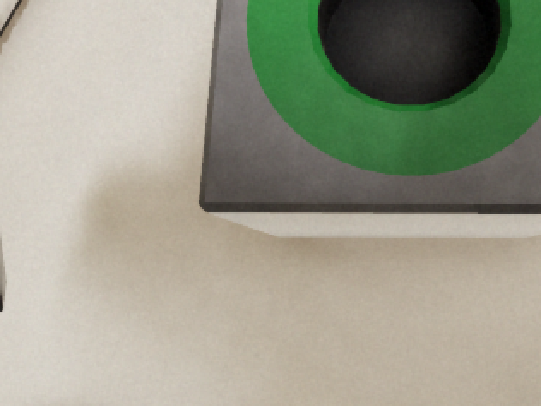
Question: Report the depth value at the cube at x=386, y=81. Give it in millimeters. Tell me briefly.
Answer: Somewhere near 117 millimetres.

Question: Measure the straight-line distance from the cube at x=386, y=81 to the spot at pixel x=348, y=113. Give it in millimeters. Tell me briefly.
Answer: Straight line: 20 millimetres.

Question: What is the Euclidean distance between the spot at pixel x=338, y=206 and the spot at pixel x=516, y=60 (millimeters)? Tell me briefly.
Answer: 39 millimetres or so.

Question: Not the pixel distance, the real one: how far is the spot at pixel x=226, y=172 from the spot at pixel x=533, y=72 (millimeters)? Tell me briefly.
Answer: Around 55 millimetres.

